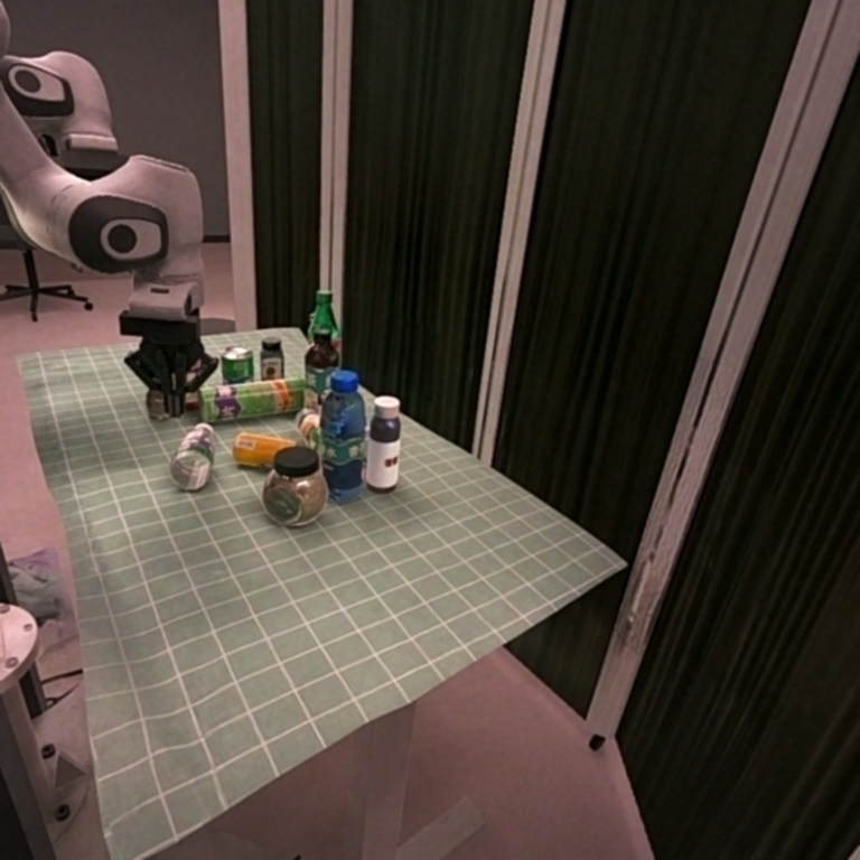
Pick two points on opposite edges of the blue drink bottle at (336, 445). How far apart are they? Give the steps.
True size ≈ 6.6 cm
Edges: (320, 445), (364, 445)
Size in the image = 364 - 320 = 44 px
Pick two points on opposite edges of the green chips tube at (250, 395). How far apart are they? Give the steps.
True size ≈ 6.1 cm
Edges: (249, 383), (254, 415)
Size in the image = √((254 - 249)² + (415 - 383)²) = 32 px
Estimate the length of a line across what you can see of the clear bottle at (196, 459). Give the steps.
True size ≈ 6.3 cm
Edges: (175, 450), (212, 466)
Size in the image = √((212 - 175)² + (466 - 450)²) = 40 px
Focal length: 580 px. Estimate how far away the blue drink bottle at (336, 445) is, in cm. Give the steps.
Distance = focal length × true size / size in the image = 580 × 6.6 / 44 = 87.0 cm
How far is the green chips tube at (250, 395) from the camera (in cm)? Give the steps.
Distance = focal length × true size / size in the image = 580 × 6.1 / 32 = 110.6 cm
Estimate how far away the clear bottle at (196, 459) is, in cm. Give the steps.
Distance = focal length × true size / size in the image = 580 × 6.3 / 40 = 91.3 cm
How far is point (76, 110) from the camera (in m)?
0.92
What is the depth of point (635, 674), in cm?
130.1
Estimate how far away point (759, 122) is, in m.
0.87
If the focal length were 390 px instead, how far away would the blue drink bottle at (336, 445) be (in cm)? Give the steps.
Distance = focal length × true size / size in the image = 390 × 6.6 / 44 = 58.5 cm
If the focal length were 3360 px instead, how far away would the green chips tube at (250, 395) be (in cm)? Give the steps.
Distance = focal length × true size / size in the image = 3360 × 6.1 / 32 = 640.5 cm
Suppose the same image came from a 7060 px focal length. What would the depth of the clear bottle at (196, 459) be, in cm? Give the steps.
Distance = focal length × true size / size in the image = 7060 × 6.3 / 40 = 1112.0 cm
